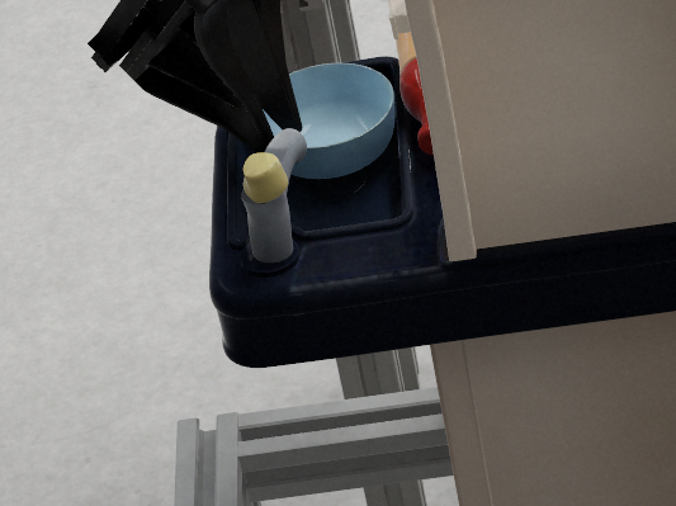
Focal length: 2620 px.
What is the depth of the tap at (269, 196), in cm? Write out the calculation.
Physical size ≈ 6.3 cm
Edges: (260, 261), (278, 133)
Size in pixels = √((278 - 260)² + (261 - 133)²) = 129 px
Distance from the camera = focal length · physical size / size in pixels = 2620 · 6.3 / 129 = 128.0 cm
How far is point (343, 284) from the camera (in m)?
1.208
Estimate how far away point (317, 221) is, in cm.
128.6
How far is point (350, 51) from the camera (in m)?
1.733
